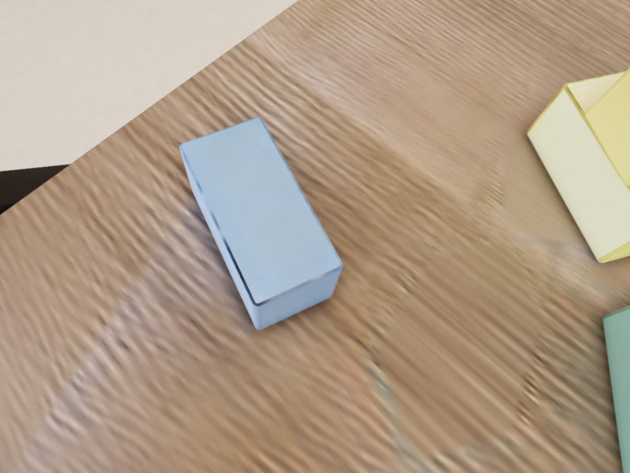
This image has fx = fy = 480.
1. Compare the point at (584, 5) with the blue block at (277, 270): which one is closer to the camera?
blue block at (277, 270)
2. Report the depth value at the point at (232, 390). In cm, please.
15.1
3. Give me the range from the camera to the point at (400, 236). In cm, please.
17.8
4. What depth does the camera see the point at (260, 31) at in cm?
21.4
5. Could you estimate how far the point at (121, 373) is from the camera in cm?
15.0
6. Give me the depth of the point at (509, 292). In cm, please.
17.2
